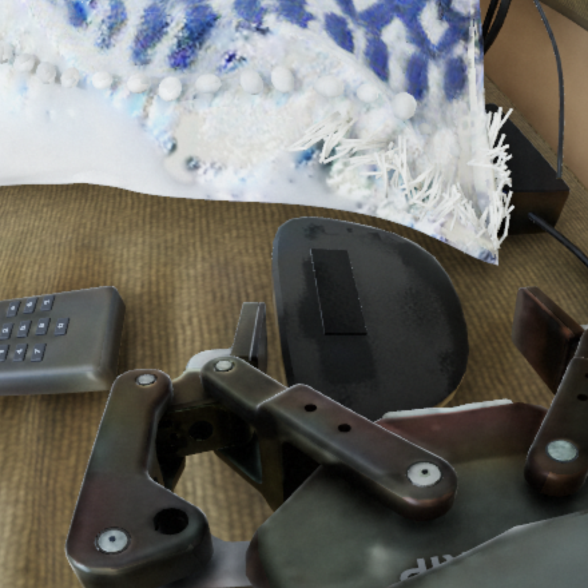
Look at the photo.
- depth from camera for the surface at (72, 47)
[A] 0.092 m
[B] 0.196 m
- B
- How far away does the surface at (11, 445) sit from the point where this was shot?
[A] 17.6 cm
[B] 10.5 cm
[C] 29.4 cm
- A
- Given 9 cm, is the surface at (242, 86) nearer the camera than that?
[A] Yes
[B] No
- B
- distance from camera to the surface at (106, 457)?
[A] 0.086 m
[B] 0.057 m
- A
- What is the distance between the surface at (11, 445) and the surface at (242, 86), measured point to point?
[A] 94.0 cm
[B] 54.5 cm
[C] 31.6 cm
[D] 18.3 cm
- D
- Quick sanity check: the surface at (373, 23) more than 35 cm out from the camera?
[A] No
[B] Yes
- A
